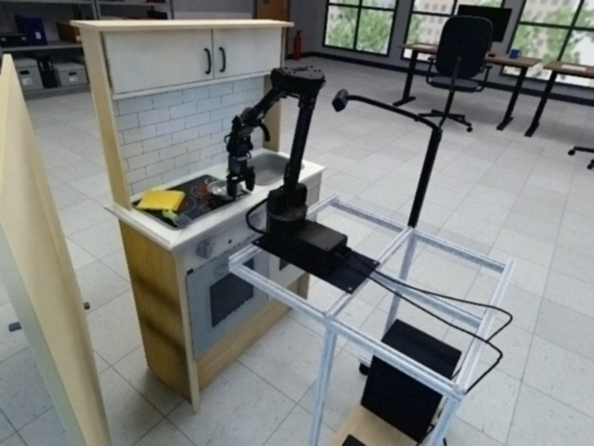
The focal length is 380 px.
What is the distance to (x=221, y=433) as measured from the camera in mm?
1193

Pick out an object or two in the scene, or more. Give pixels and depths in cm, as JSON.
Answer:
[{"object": "yellow folded cloth", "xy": [154, 198], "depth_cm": 103.0}, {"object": "silver toy wok", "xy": [214, 190], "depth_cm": 109.6}]

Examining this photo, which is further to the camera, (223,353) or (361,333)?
(223,353)

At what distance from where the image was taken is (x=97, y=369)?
1.355 metres

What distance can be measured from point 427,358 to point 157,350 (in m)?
0.853

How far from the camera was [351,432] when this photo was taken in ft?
3.725

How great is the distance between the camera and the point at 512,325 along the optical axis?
1693 mm

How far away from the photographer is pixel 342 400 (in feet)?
4.336

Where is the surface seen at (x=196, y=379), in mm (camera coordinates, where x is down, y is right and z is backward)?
(478, -308, -1164)

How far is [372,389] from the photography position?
1148mm

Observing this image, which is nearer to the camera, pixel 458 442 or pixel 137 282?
pixel 137 282

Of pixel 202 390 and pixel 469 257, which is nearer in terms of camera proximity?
pixel 469 257

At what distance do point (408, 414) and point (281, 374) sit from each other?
1.571ft

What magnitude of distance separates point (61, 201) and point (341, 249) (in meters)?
2.138

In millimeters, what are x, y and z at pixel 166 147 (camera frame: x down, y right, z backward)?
(-218, -375, -1094)

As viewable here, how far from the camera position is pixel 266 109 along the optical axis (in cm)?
83.5

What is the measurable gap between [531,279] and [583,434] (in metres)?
0.873

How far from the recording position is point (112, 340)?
1467 millimetres
